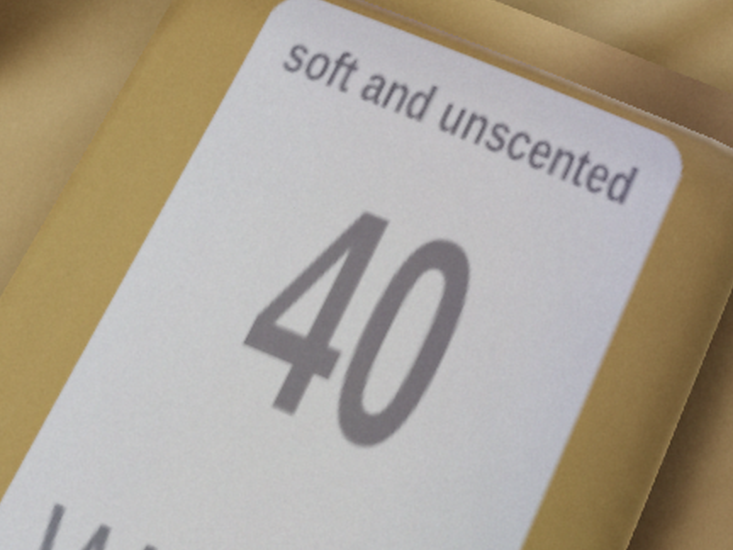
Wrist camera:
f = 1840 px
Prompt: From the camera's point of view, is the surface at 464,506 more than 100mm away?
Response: Yes.

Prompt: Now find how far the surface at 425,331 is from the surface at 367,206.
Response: 15mm.

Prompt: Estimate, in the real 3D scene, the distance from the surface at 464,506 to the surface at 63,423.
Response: 41mm.

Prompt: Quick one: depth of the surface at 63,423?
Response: 183mm.

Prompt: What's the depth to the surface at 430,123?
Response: 199mm.

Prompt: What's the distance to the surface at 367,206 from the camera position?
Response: 194mm.

